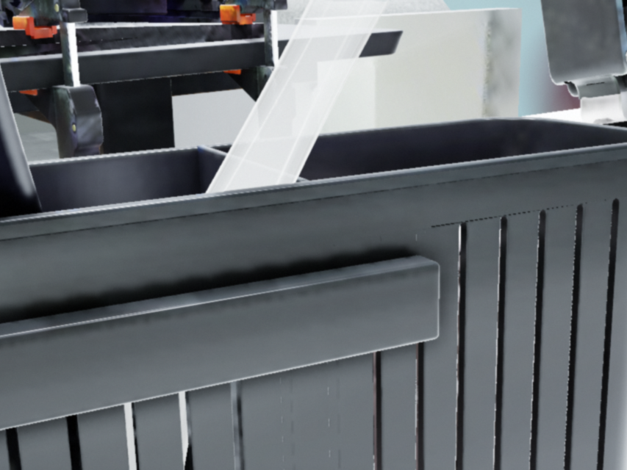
**What's the length of the vector from the spot at <403, 438> to the clear ladle at <291, 98>? Tell me briefly.**
I'd say 8.0 centimeters.

**camera to the clear ladle at <291, 98> distance pls
Tell me briefly.**
14.2 centimeters.

**Could you check if the spot at <67, 315> is closer to the camera than 30 centimeters?**
yes

**Give me the range from the camera to the spot at <228, 205>. Tell me briefly.**
15.5 centimeters from the camera.

**How far apart, point to point, are the spot at <595, 374> and the spot at <554, 153>? Tell me briefly.**
Just about 5.4 centimeters.

**Checking: how far is the spot at <195, 334> from my camera right now? Tell me briefly.**
The spot at <195, 334> sits about 15.2 centimeters away.

**Not the pixel distance, the real one: how far is the spot at <228, 205> from the spot at <67, 315>? Tell me briefly.**
Roughly 3.2 centimeters in a straight line.

